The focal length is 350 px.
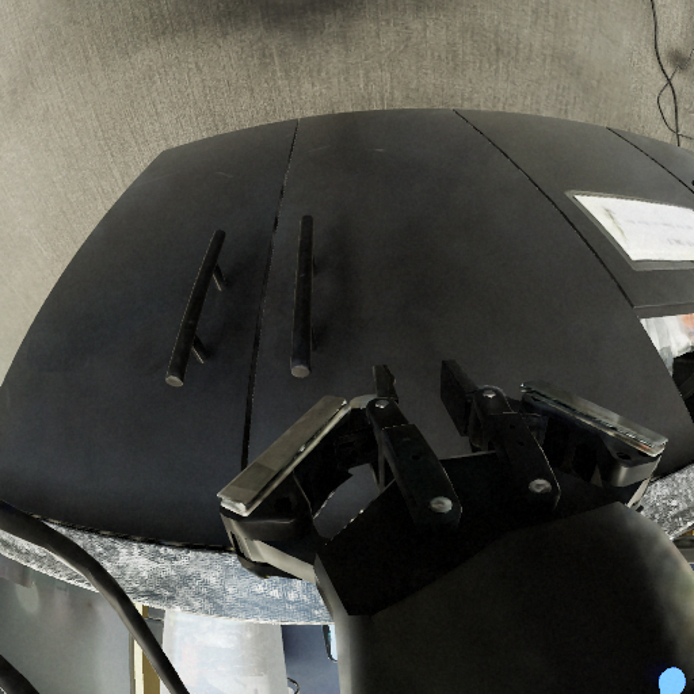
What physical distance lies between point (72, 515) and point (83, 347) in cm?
16.1

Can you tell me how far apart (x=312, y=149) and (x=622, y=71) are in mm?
880

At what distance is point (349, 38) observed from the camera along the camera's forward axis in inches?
21.40

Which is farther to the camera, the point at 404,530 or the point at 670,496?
the point at 670,496

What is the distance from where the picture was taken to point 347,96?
0.653 m

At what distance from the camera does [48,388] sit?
0.790ft

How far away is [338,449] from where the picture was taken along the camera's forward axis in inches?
4.67

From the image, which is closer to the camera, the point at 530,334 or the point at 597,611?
the point at 597,611

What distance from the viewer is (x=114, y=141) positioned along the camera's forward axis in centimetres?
65.2

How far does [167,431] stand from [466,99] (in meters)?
0.871

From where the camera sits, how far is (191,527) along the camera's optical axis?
16.8 centimetres

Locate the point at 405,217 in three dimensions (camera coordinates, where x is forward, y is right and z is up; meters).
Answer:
(0.329, 0.058, 0.127)

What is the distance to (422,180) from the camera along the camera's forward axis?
37.8cm

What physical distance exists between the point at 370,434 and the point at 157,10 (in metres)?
0.902

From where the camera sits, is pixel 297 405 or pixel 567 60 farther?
pixel 567 60

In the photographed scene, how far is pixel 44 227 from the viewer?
0.790 m

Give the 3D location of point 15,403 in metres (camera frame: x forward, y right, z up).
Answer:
(0.234, -0.322, -0.055)
